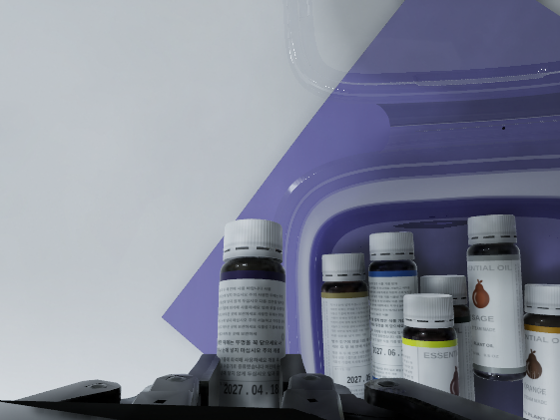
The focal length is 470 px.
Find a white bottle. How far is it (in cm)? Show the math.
Location: (502, 303)
Edges: (492, 243), (500, 380)
Size in the image = √((500 - 492)² + (380 - 243)²) = 137 px
Actual size ≈ 6.4 cm
Distance from the camera = focal length × actual size / size in the image = 470 × 6.4 / 137 = 22.0 cm
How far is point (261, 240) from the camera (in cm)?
16.3
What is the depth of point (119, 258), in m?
0.27
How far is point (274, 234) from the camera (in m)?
0.17
